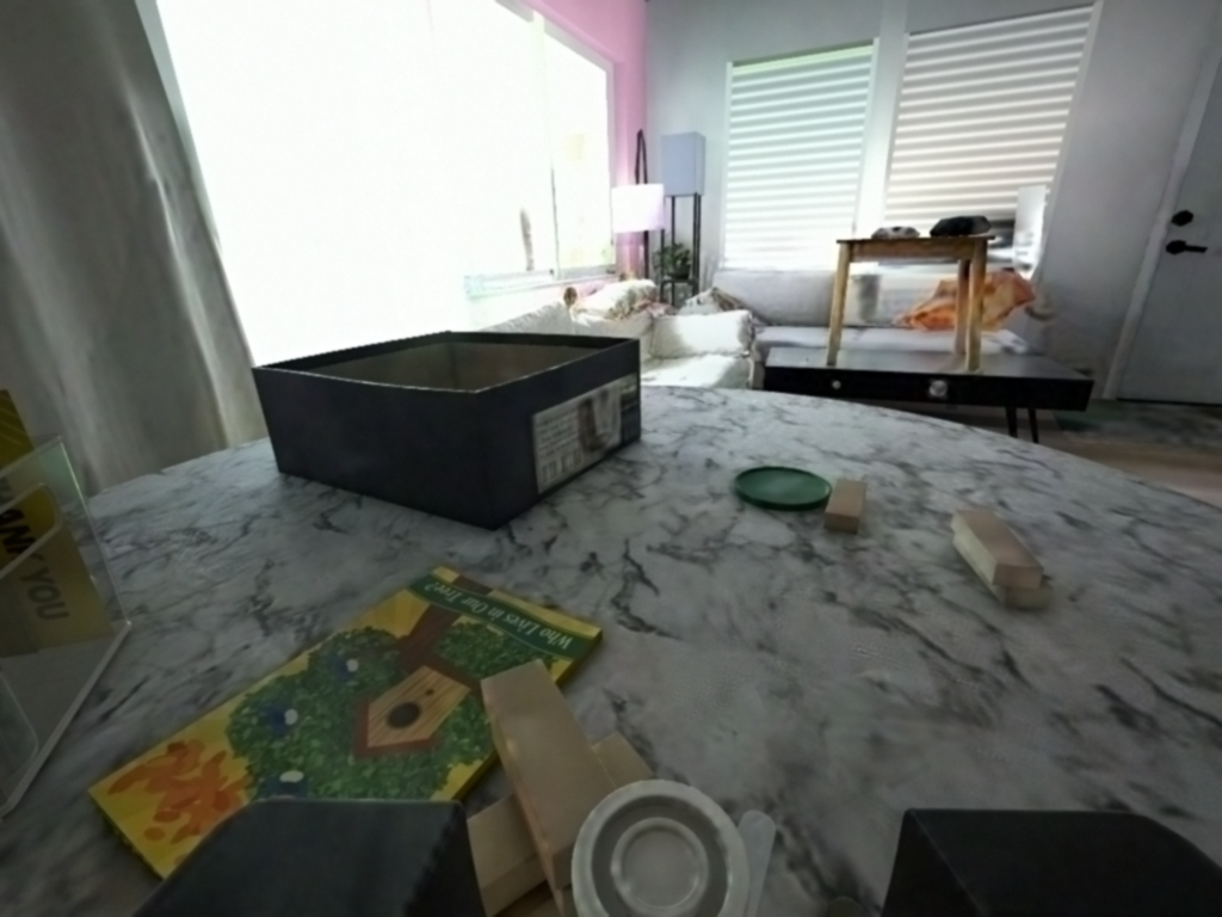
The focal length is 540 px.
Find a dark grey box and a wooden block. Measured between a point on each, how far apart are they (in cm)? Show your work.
Dark grey box: pixel (350, 429), depth ≈ 49.6 cm
Wooden block: pixel (973, 531), depth ≈ 36.2 cm
Gap across the image ≈ 48.4 cm
Depth gap = 49.6 − 36.2 = 13.4 cm
Total distance = √(gap across the image² + depth gap²) = √(48.4² + 13.4²) = 50.2 cm
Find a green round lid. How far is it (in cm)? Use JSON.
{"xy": [772, 486], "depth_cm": 50.1}
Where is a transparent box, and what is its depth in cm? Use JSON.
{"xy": [59, 664], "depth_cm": 27.3}
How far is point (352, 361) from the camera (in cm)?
64.0
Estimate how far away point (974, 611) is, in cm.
33.3
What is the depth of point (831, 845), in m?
0.207
